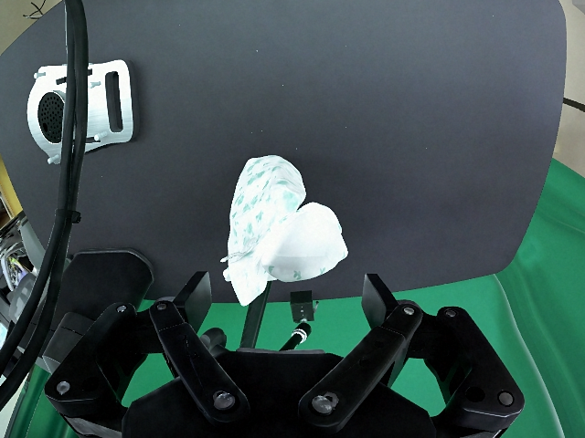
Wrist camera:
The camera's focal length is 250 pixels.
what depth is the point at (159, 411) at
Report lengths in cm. about 5 cm
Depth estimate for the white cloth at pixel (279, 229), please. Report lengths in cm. about 21 cm
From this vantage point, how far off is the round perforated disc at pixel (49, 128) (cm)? about 26 cm
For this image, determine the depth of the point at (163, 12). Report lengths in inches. about 9 in
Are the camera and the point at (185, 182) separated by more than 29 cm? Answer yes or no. yes
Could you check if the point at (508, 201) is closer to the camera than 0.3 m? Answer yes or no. no
